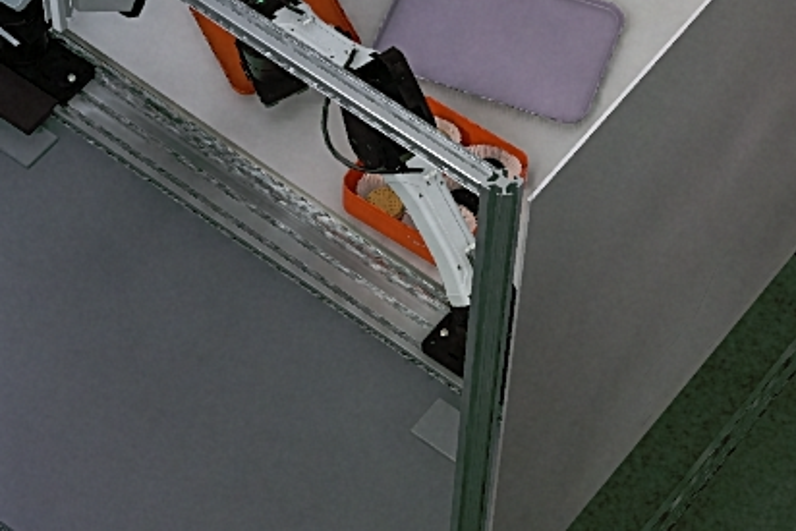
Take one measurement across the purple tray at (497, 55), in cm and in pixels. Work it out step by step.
True size ≈ 31.5 cm
Opposite edges: (392, 1), (606, 69)
Apparent size = sqrt((606 - 392)^2 + (69 - 1)^2) = 225 px
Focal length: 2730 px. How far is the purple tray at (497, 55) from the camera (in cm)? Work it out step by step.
Depth = focal length * true size / apparent size = 2730 * 31.5 / 225 = 382.2 cm
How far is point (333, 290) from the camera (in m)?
3.55
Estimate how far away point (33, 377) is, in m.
3.47
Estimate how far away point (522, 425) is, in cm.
299.0
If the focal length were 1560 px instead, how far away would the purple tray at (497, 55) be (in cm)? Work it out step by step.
Depth = focal length * true size / apparent size = 1560 * 31.5 / 225 = 218.4 cm
